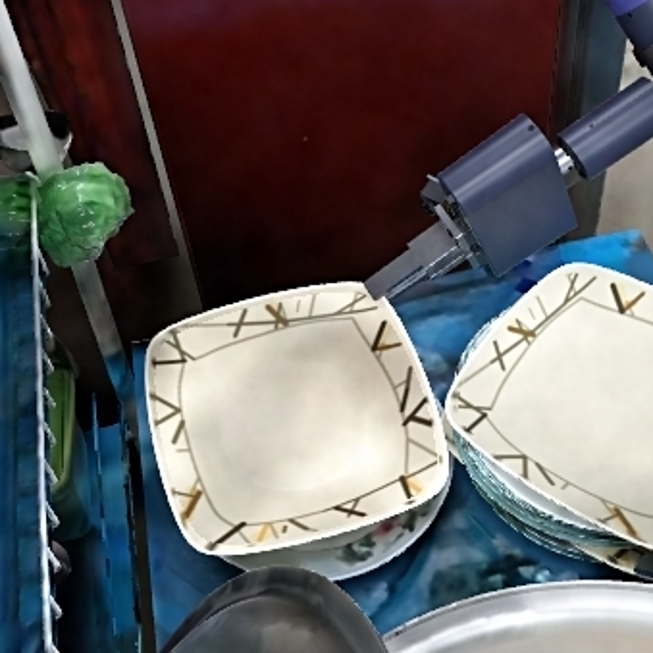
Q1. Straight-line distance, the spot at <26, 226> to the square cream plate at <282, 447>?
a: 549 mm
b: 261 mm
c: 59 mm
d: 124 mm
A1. b: 261 mm

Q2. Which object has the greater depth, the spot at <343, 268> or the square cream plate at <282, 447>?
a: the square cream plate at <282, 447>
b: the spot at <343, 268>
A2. b: the spot at <343, 268>

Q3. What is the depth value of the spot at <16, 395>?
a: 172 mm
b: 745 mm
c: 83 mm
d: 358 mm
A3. b: 745 mm

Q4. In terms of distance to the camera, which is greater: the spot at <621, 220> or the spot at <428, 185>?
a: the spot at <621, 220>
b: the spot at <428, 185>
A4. a: the spot at <621, 220>

